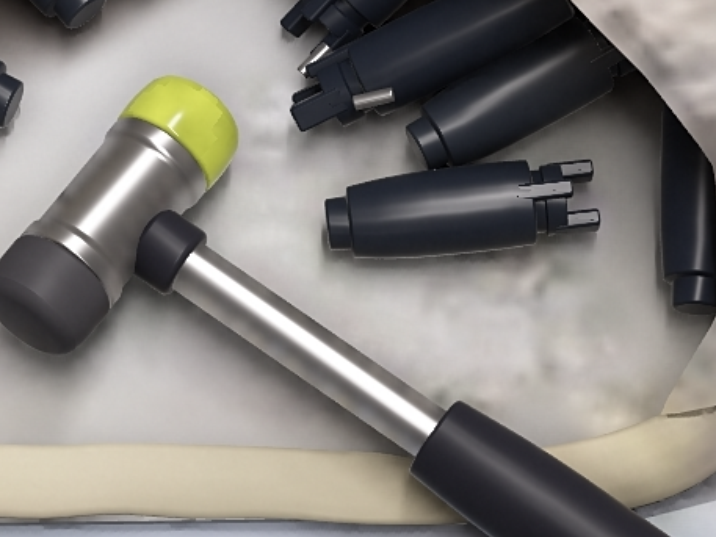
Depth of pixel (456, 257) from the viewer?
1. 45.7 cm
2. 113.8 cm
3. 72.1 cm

3

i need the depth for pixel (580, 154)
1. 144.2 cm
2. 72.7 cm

2

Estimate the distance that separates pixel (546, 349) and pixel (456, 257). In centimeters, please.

2.7 cm

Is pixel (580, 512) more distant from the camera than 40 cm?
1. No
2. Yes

2

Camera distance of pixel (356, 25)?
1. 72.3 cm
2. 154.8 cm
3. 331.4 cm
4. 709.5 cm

1

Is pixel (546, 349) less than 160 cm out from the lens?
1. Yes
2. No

1

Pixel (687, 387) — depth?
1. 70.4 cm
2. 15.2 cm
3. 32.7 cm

1

